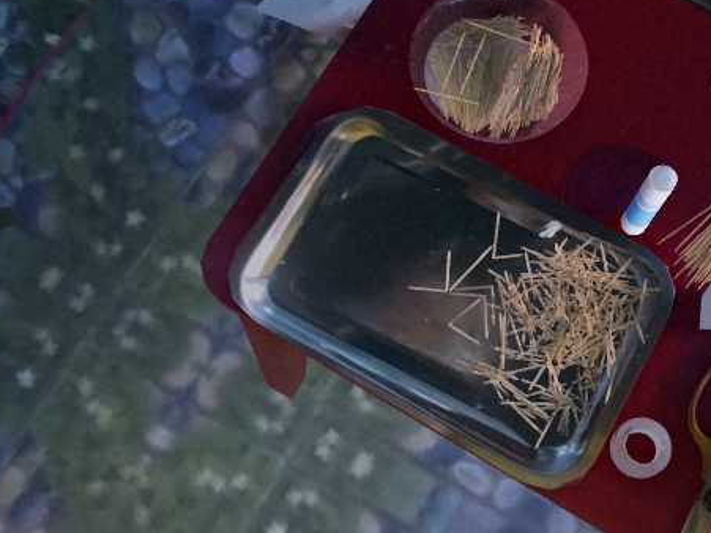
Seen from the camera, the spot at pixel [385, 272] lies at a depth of 105 cm.
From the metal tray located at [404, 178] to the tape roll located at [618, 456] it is 28 cm.
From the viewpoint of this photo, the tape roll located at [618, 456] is 100 cm away.
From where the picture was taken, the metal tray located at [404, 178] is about 107 cm away.
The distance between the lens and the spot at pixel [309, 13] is 161 cm.
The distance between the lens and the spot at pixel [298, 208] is 106 cm.
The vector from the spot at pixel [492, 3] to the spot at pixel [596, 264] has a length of 24 cm.
